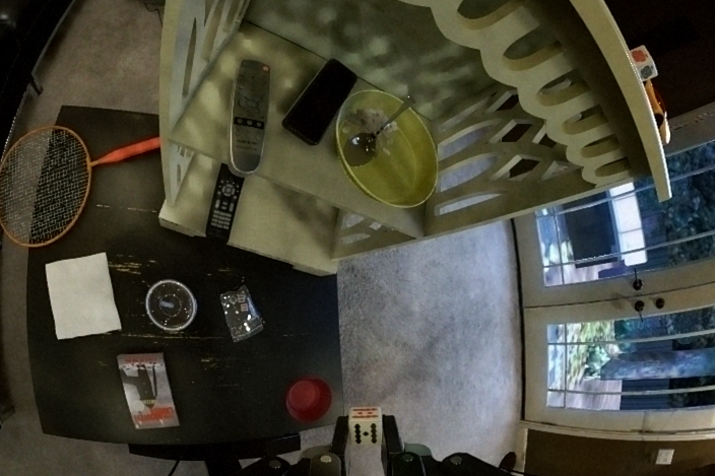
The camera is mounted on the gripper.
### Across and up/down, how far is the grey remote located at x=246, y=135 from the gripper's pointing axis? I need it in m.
left 0.129 metres / up 0.222 metres

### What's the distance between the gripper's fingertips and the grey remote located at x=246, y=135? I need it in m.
0.299 metres

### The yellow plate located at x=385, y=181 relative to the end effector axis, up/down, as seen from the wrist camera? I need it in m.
up 0.200 metres

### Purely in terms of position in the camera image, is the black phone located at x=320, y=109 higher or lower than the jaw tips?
higher

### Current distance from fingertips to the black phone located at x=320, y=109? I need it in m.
0.360 metres

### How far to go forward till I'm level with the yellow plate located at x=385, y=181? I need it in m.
0.281 metres

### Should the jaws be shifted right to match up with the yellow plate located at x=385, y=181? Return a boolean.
true

